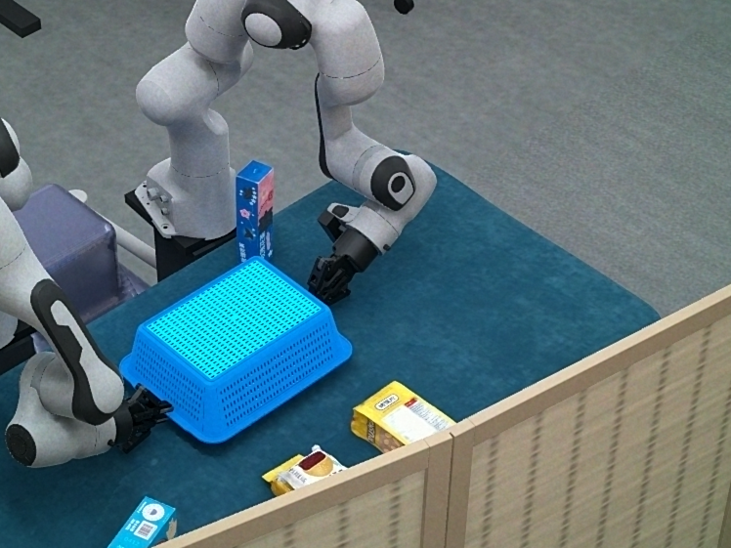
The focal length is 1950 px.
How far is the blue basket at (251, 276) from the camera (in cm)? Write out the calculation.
Real size ≈ 25.2 cm
Edges: (193, 292), (271, 411)
Size in pixels = √((271 - 193)² + (411 - 292)²) = 142 px
Depth = focal length × real size / size in pixels = 1950 × 25.2 / 142 = 346.1 cm
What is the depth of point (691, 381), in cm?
230.6
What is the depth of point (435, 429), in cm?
324.4
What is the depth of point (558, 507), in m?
2.298
